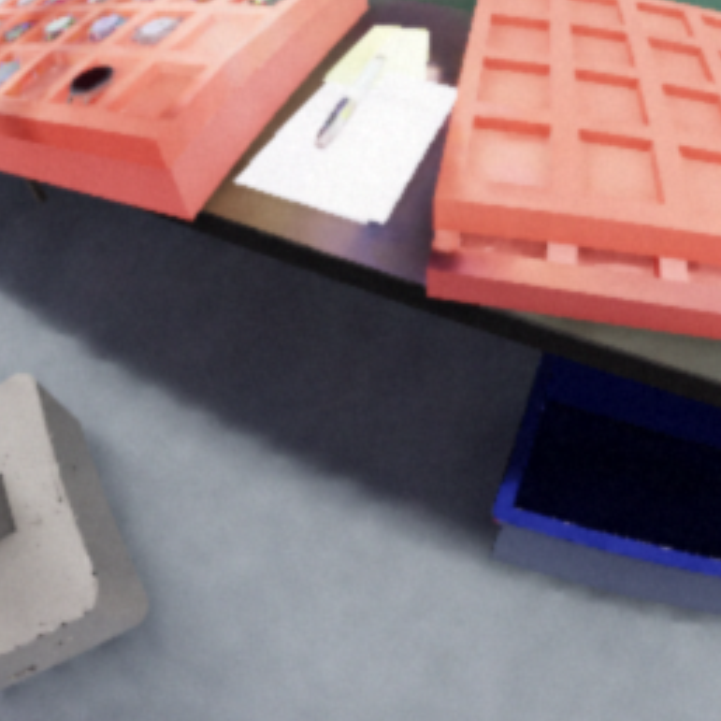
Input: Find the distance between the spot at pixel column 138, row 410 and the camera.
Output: 48.5 in
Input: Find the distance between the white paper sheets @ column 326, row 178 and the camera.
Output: 16.7 in
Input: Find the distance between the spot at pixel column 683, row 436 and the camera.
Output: 41.4 in
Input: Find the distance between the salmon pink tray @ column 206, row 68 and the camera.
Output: 15.1 in
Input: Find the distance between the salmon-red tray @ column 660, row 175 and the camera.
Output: 12.8 in
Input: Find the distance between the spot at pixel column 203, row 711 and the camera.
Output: 35.9 in
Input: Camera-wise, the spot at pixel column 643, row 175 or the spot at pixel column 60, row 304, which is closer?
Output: the spot at pixel column 643, row 175
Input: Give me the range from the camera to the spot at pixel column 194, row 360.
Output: 50.5 in
